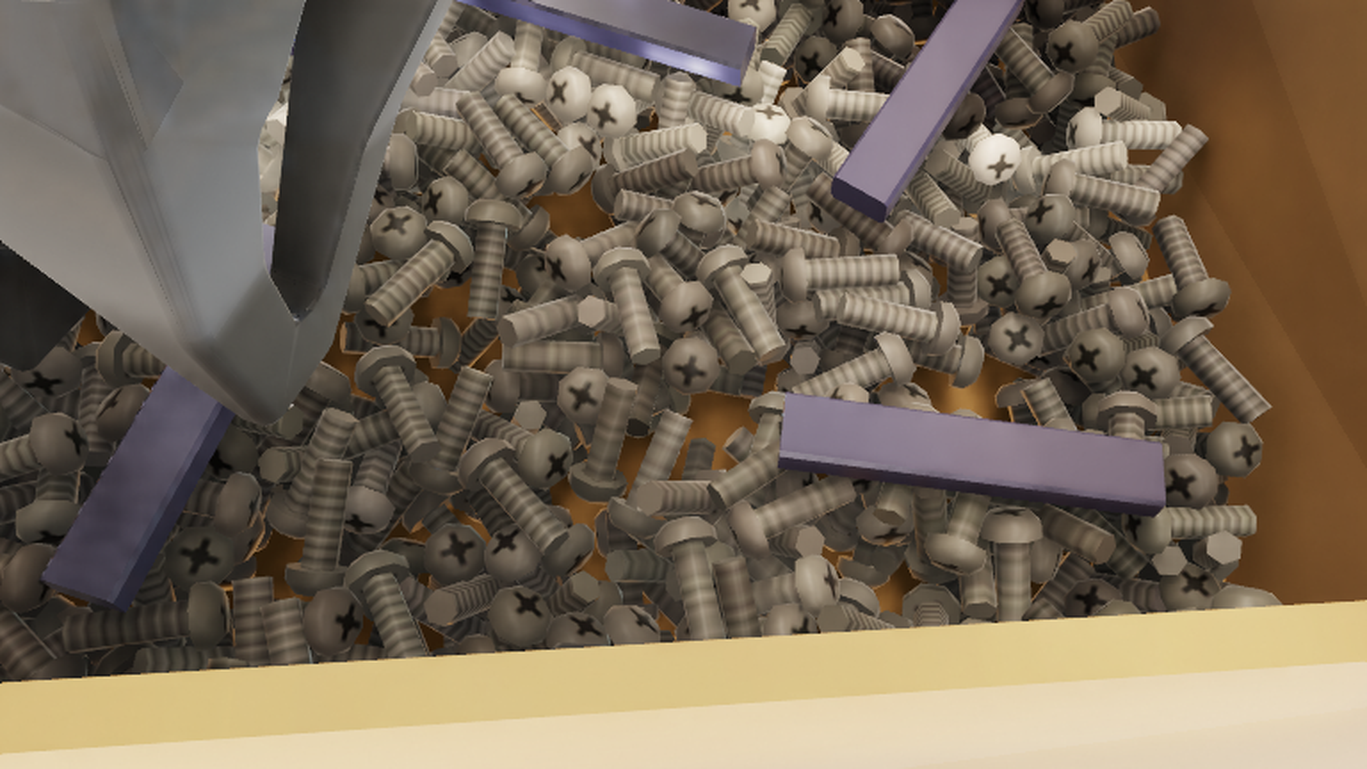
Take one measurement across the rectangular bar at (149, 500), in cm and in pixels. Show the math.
Real span ≈ 1.0 cm
Edges: (101, 472), (177, 517)
Apparent span = √((177 - 101)² + (517 - 472)²) = 88 px
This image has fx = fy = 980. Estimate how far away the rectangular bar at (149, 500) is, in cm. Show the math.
Depth = focal length × real span / apparent span = 980 × 1.0 / 88 = 11.1 cm
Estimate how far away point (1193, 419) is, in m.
0.14
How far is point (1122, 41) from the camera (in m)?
0.17
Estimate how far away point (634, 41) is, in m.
0.15
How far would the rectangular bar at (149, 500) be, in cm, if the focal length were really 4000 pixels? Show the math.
Depth = focal length × real span / apparent span = 4000 × 1.0 / 88 = 45.5 cm
